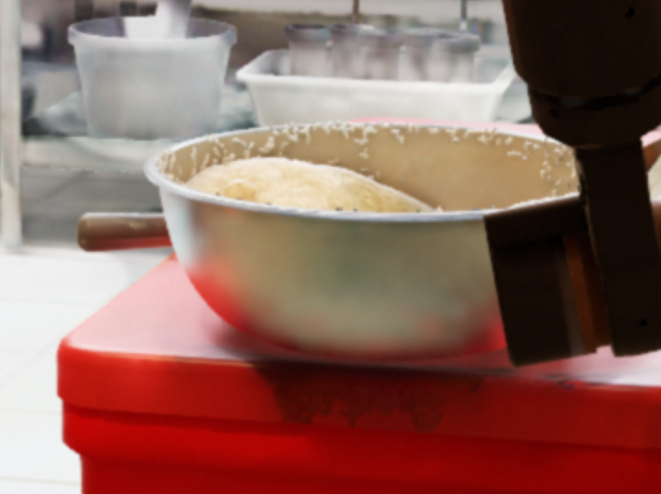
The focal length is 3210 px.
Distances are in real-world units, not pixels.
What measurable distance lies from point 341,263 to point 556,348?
0.74 metres

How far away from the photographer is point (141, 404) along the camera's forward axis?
90.86 inches

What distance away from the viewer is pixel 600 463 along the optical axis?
7.360ft

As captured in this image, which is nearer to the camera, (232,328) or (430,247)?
(430,247)

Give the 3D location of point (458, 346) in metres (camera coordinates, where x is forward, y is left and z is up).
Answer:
(2.251, -0.090, -0.070)

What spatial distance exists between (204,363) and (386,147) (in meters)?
0.30

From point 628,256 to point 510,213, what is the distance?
2.25 inches

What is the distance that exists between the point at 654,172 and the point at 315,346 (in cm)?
57.1

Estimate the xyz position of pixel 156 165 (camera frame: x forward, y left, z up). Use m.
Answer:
(2.329, 0.126, 0.059)

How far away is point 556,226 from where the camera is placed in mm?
1450

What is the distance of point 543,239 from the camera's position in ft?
4.77

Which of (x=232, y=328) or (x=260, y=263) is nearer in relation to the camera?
(x=260, y=263)

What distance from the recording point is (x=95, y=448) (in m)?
2.33

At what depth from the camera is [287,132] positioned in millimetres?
2489

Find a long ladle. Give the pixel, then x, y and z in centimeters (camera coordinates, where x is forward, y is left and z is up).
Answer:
(147,226), at (261.1, 14.9, 1.7)

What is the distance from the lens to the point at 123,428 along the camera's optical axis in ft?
7.61

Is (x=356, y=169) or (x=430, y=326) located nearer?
(x=430, y=326)

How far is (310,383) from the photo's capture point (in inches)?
89.60
